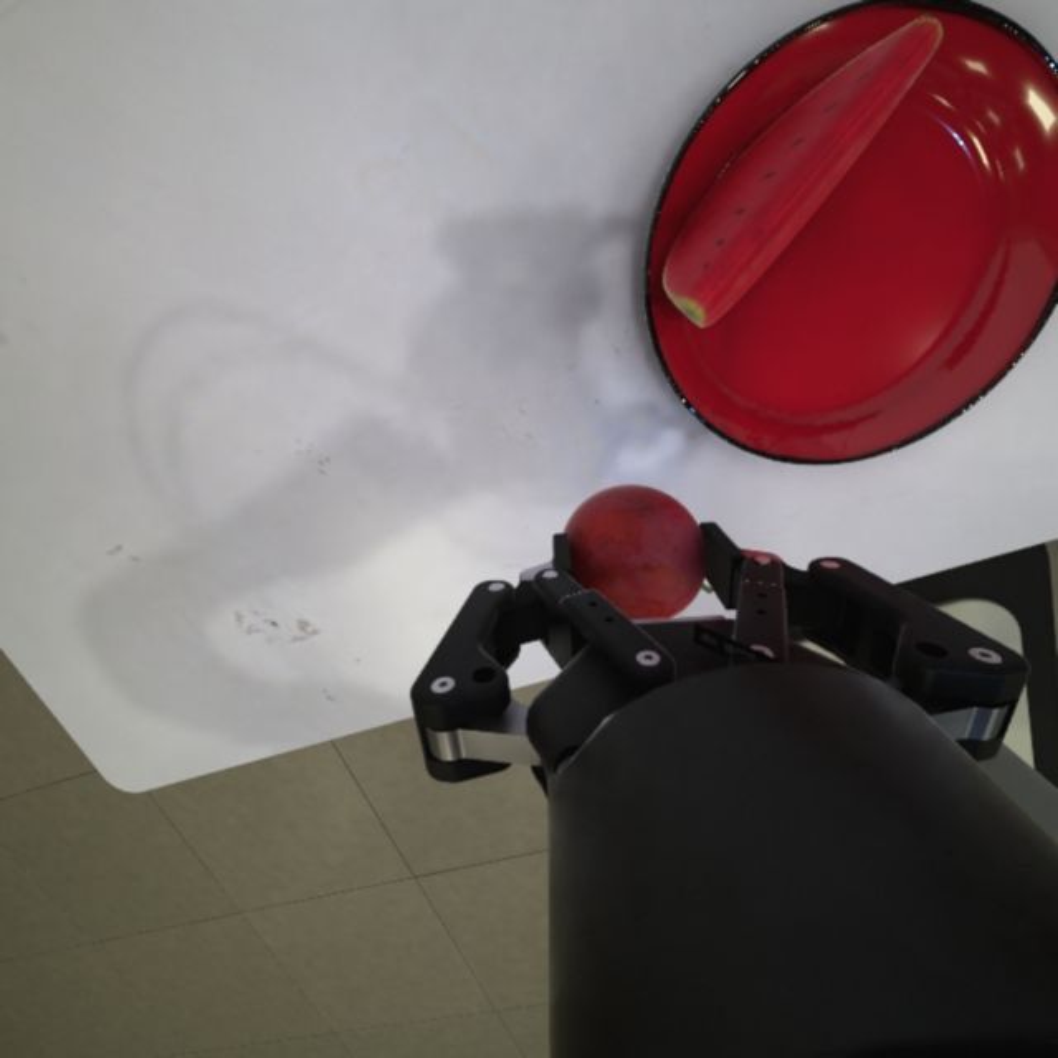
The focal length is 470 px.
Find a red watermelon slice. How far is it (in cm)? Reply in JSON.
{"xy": [835, 119], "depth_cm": 22.3}
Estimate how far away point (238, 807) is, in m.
1.290
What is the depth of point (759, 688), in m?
0.071
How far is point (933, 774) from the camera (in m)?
0.057
